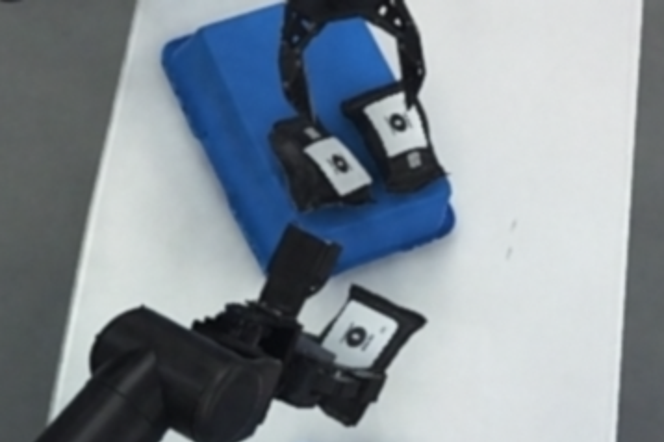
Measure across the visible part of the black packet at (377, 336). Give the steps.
Real span: about 6.8 cm
Edge pixels: (339, 314), (399, 350)
Apparent span = sqrt((399 - 339)^2 + (350 - 314)^2) = 70 px
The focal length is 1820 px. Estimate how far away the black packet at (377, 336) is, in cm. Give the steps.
Depth = focal length * real span / apparent span = 1820 * 6.8 / 70 = 176.8 cm
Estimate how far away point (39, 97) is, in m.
2.825
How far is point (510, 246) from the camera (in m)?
2.044
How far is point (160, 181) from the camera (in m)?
1.960
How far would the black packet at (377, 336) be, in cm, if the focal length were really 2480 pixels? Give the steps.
Depth = focal length * real span / apparent span = 2480 * 6.8 / 70 = 240.9 cm
